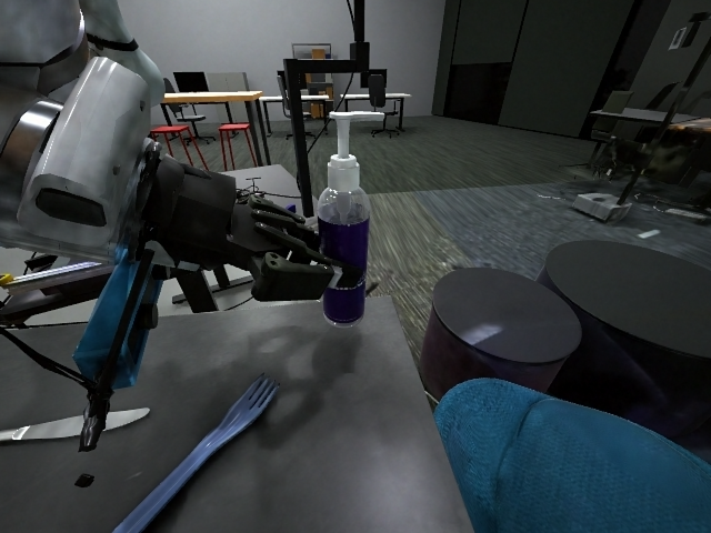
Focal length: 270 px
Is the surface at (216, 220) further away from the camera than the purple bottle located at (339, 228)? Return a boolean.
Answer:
False
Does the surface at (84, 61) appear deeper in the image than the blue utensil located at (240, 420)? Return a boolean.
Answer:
False
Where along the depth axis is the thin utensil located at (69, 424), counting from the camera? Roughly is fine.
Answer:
The camera sees the thin utensil located at (69, 424) at a depth of 25 cm.
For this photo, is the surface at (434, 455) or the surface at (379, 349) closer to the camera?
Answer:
From the camera's viewpoint, the closer of the surface at (434, 455) and the surface at (379, 349) is the surface at (434, 455).
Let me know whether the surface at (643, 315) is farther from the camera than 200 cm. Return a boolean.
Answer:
False
